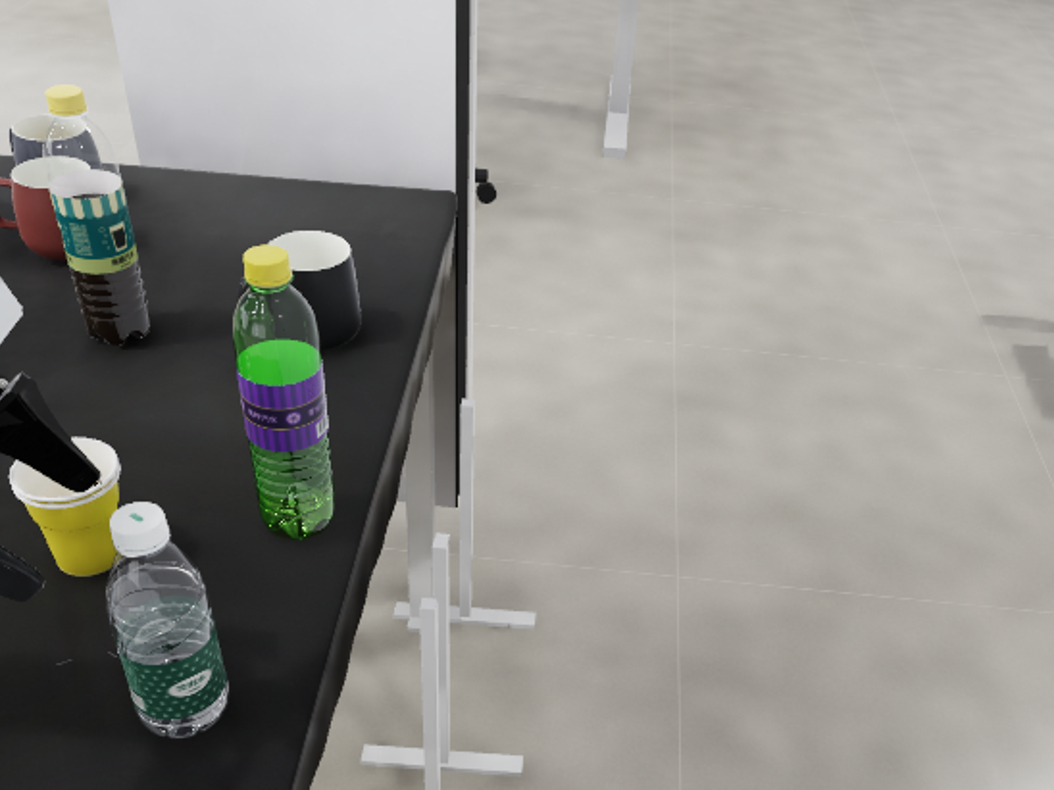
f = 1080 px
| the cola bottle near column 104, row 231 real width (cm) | 6 |
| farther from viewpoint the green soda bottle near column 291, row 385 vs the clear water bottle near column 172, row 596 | green soda bottle |
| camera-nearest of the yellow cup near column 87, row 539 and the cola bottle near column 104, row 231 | yellow cup |
